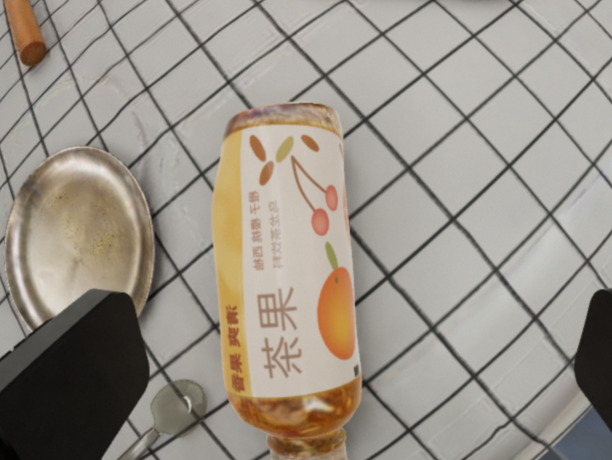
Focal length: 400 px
Sideways adjustment for the fruit drink bottle at (295, 335)? Use millimetres. Number only. Positive means right.
-25
Sideways adjustment for point (315, 24)? Use millimetres. Number only. Use signs: + is right.
-26
Sideways adjustment for point (215, 51)? Use millimetres. Number only. Positive means right.
-93
Sideways adjustment for point (448, 227)? Use millimetres. Number only. Count right as positive.
51
In camera terms, does the TCP go up or down to point at the fruit drink bottle at (295, 335)?
down
